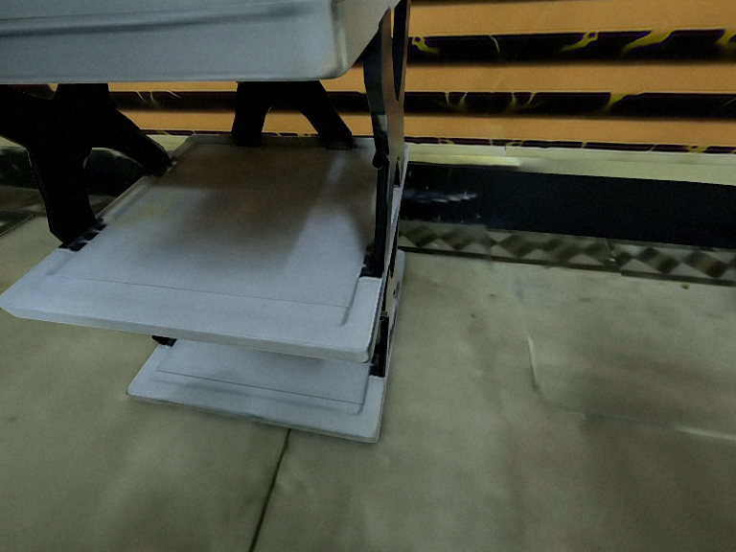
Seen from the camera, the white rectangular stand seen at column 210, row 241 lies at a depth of 10 inches.
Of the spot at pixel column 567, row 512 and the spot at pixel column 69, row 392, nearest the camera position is the spot at pixel column 567, row 512.
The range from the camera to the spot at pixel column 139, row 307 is 8 inches.
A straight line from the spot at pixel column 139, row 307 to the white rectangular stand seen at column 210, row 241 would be 3 inches long.
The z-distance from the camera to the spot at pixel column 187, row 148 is 14 inches.
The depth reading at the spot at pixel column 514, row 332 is 14 inches.
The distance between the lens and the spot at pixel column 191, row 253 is 10 inches.
